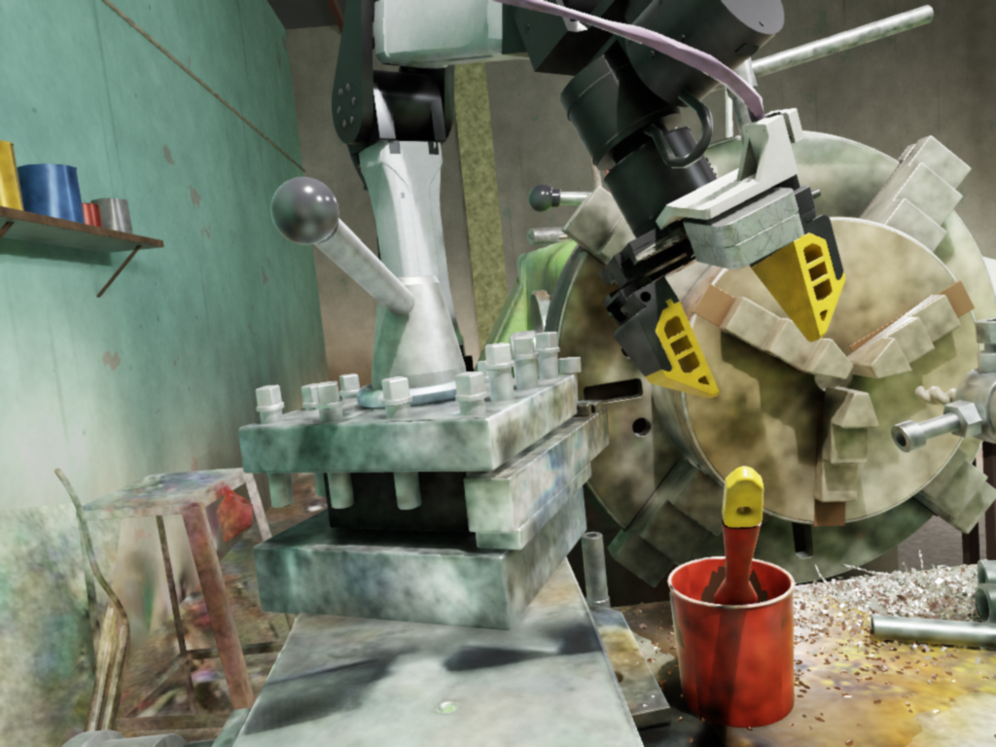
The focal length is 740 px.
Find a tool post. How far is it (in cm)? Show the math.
Position in the image: (475, 494)
Opposite edges: (418, 387), (448, 625)
Span in pixels = √((448 − 418)² + (625 − 387)²) = 240 px
Real span ≈ 11.5 cm
Depth = focal length × real span ÷ span in pixels = 740 × 11.5 ÷ 240 = 35.5 cm
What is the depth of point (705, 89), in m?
0.40
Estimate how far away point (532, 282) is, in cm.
122.0
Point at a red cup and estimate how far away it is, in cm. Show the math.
Position in the image: (747, 679)
Opposite edges: (676, 641), (793, 641)
Span in pixels = 793 − 676 = 117 px
Real span ≈ 5.4 cm
Depth = focal length × real span ÷ span in pixels = 740 × 5.4 ÷ 117 = 34.2 cm
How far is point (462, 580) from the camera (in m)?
0.33
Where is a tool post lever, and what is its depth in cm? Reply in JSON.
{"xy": [412, 308], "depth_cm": 38.3}
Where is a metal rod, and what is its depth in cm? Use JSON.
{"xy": [925, 16], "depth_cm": 53.7}
